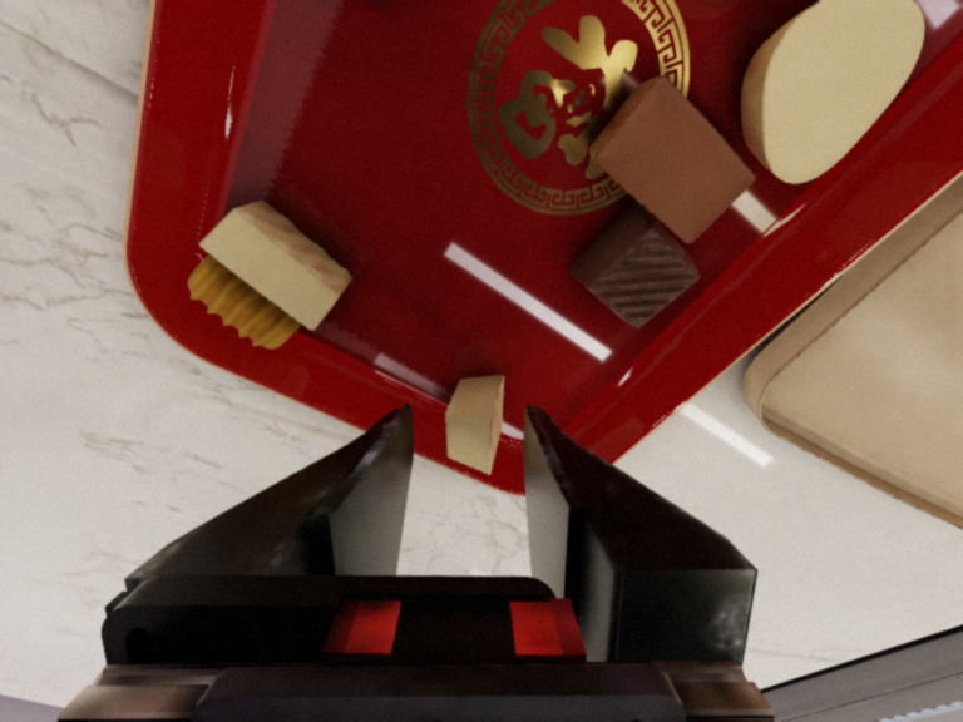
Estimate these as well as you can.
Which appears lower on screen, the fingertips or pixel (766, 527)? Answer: pixel (766, 527)
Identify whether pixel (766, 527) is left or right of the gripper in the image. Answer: right
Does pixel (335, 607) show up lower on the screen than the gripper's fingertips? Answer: yes
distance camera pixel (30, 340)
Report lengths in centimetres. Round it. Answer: 15 centimeters
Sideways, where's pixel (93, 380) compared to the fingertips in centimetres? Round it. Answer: left 15 centimeters
